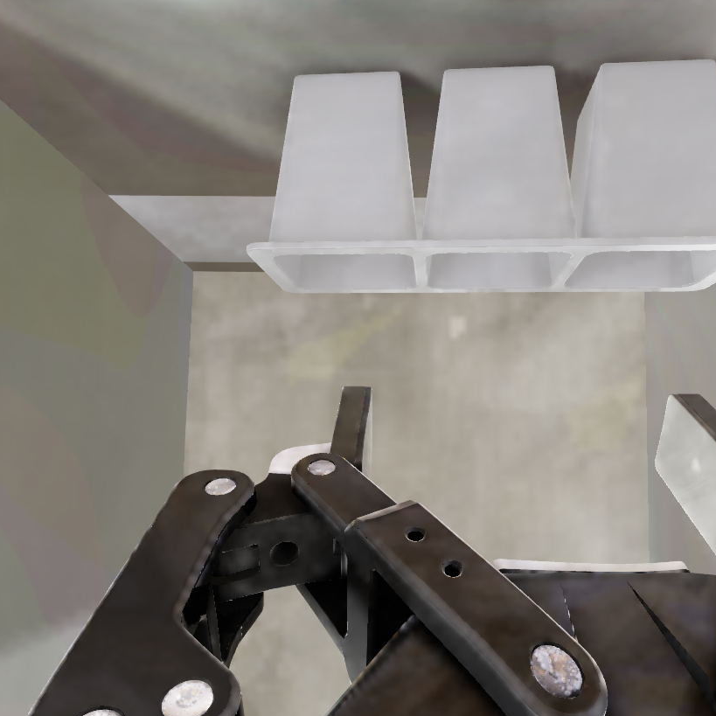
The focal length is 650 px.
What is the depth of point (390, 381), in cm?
39.9
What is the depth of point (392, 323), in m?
0.402
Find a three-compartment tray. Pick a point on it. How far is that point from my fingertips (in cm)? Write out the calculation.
Where the fingertips would meet: at (506, 410), depth ≈ 17.0 cm
Three-compartment tray: at (646, 169), depth ≈ 17.1 cm
Forward = object depth - fingertip depth = 17.1 - 17.0 = 0.1 cm
Right of the fingertips ≈ 3.7 cm
Down from the fingertips ≈ -6.3 cm
Total distance = sqrt(forward^2 + right^2 + down^2) = sqrt(0.1^2 + 3.7^2 + (-6.3)^2) = 7.3 cm
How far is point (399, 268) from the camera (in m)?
0.214
